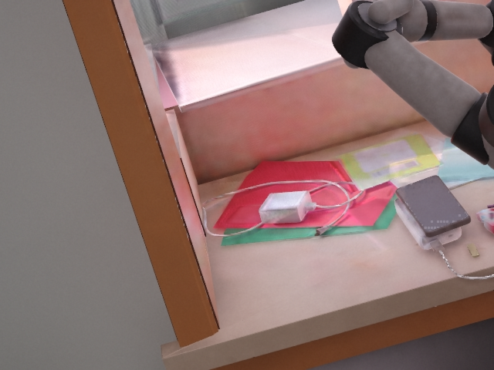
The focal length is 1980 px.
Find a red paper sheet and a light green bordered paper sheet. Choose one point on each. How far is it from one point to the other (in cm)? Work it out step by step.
Red paper sheet: at (322, 168), depth ≈ 348.8 cm
Light green bordered paper sheet: at (411, 161), depth ≈ 341.9 cm
Offset in the image plane ≈ 15.2 cm
Depth offset = 348.8 - 341.9 = 6.9 cm
Total distance = sqrt(offset in the image plane^2 + depth offset^2) = sqrt(15.2^2 + 6.9^2) = 16.7 cm
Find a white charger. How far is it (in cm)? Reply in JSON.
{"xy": [285, 203], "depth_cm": 335.5}
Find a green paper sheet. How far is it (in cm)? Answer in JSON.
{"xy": [256, 237], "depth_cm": 334.6}
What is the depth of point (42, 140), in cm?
295.2
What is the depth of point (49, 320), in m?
3.096
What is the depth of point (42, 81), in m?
2.908
